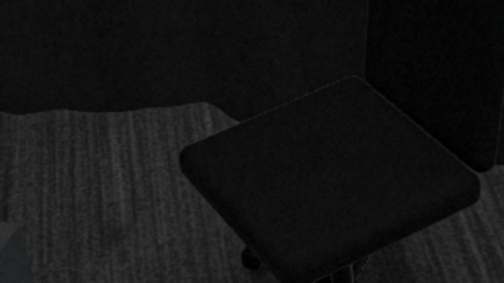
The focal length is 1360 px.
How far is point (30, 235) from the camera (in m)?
3.44
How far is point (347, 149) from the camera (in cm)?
283.7
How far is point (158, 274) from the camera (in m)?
3.27
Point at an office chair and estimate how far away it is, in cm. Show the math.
Position in the image: (283, 187)
Endpoints: (208, 135), (495, 163)
Span in pixels = √((495 - 208)² + (163 - 135)²) = 288 px
Real span ≈ 61.4 cm
Distance = focal length × real span / span in pixels = 1360 × 61.4 / 288 = 289.9 cm
